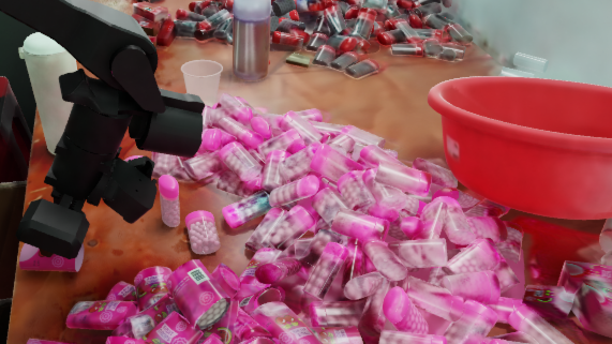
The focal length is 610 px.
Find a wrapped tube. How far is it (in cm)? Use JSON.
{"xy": [193, 295], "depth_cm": 57.9}
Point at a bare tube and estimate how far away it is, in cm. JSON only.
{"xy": [284, 230], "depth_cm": 74.1}
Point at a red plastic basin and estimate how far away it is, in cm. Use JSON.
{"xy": [527, 149], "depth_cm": 69.6}
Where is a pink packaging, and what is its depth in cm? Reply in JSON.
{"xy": [108, 318], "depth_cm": 62.1}
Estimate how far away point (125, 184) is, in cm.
64.0
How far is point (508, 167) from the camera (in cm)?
72.3
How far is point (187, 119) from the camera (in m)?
0.625
